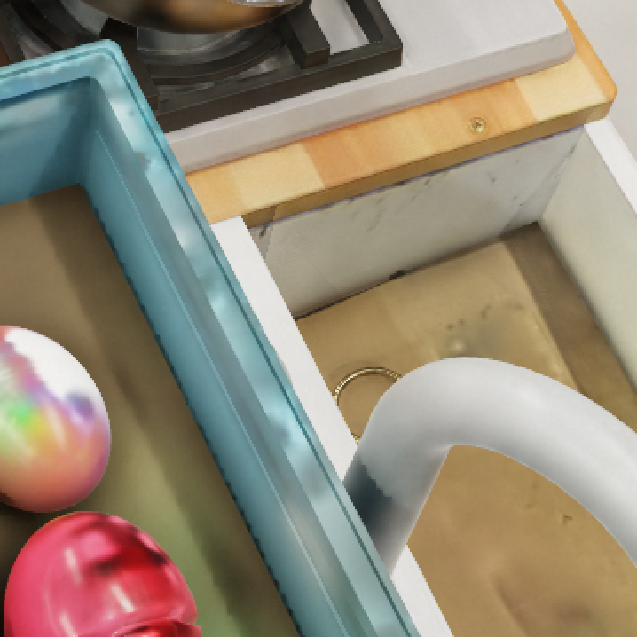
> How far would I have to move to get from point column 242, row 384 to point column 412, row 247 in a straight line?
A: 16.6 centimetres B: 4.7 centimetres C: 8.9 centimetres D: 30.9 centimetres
D: 30.9 centimetres
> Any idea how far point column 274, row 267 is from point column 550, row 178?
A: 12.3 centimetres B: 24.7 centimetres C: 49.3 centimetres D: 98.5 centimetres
A: 12.3 centimetres
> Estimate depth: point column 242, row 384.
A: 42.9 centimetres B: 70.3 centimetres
A: 42.9 centimetres
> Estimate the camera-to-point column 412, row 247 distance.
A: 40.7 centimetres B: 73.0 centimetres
B: 73.0 centimetres
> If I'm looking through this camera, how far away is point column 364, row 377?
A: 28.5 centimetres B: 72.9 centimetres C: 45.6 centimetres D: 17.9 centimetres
B: 72.9 centimetres
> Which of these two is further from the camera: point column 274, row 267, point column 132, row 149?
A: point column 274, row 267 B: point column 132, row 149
A: point column 274, row 267
